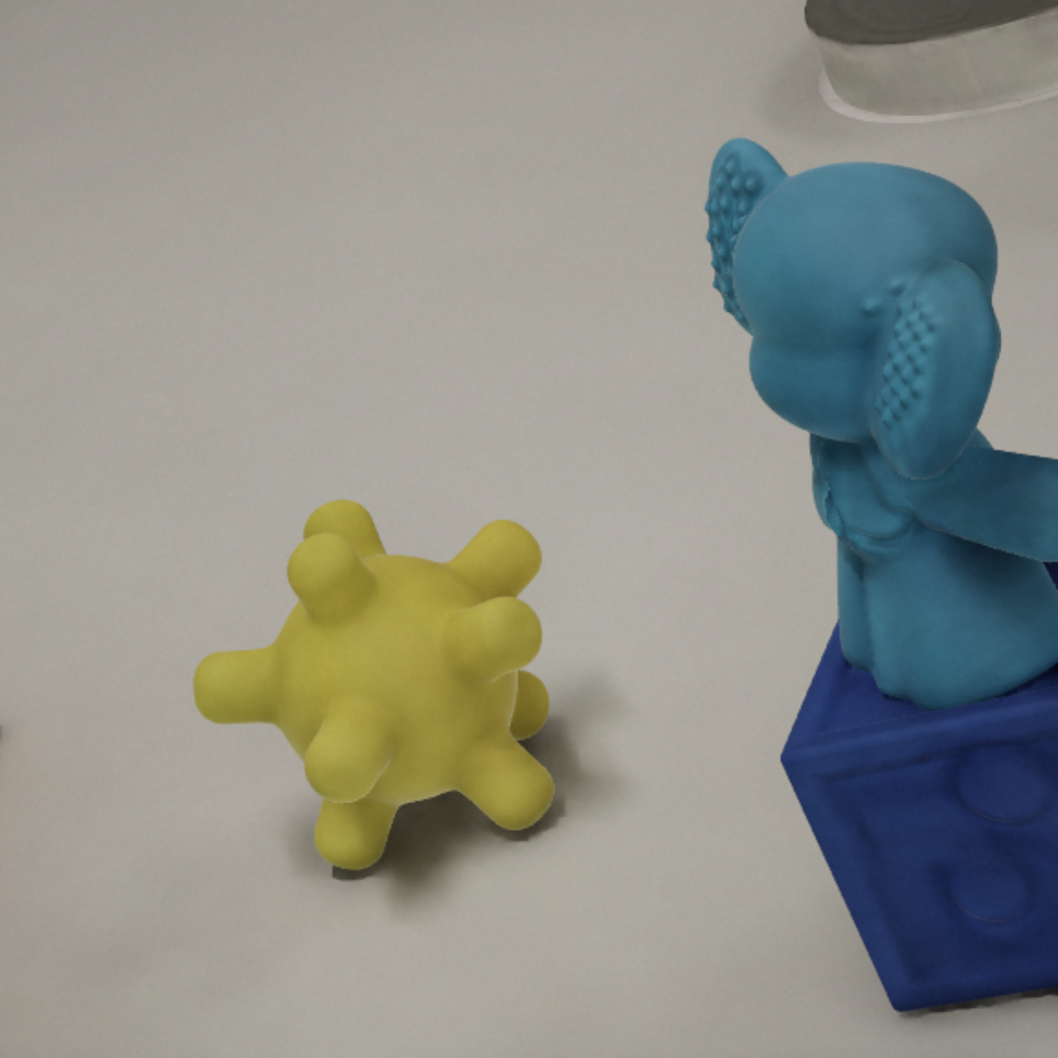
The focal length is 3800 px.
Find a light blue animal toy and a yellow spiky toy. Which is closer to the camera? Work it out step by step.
Light blue animal toy: at (827, 294), depth ≈ 58.2 cm
Yellow spiky toy: at (366, 706), depth ≈ 73.2 cm
Comparison: 58.2 < 73.2
Closer to the camera: light blue animal toy
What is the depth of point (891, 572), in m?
0.605
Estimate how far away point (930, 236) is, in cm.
58.0
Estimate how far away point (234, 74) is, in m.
1.333
